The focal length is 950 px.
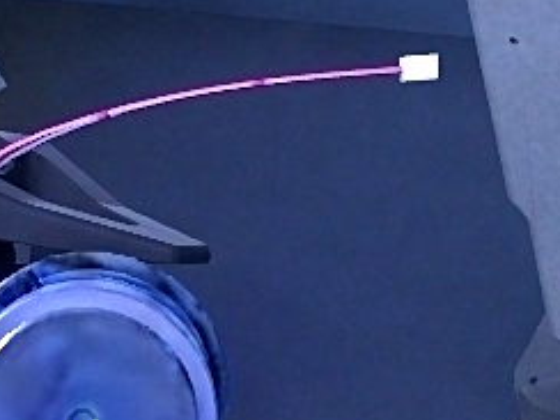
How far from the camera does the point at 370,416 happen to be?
5.015 feet

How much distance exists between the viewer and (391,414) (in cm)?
152.1

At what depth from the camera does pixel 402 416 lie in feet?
4.96

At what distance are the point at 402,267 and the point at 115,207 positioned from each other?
5.103ft

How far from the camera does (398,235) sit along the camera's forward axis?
1.80 m

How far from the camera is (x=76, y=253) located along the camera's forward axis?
17.3 centimetres

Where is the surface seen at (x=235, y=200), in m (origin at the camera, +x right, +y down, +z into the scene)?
(-0.099, -0.018, 2.007)

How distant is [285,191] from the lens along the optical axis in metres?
1.98

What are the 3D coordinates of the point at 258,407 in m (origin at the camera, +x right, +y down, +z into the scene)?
(-0.040, 0.334, 1.602)

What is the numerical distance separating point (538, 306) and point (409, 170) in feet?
1.40

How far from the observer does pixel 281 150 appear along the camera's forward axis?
82.00 inches

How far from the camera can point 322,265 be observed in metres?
1.80
